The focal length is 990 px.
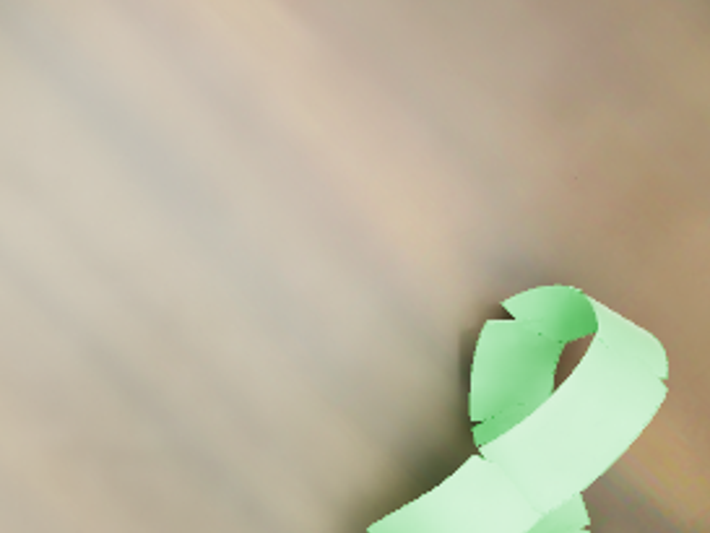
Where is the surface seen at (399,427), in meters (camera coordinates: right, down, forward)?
(0.013, 0.048, 0.297)

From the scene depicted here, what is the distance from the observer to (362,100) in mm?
295

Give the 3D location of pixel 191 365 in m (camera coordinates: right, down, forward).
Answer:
(-0.048, 0.029, 0.288)

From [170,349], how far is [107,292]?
0.082ft

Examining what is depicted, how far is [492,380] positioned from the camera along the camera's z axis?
0.29 metres

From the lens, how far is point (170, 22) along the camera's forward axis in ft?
0.94

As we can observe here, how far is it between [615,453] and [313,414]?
0.299 ft

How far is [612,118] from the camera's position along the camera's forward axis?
1.002 ft

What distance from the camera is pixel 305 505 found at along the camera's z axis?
29.3cm

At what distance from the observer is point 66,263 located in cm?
28.2

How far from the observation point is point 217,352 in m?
0.29

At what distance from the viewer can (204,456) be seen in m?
0.29

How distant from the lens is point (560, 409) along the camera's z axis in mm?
232

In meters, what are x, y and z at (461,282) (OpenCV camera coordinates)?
(0.030, 0.005, 0.300)
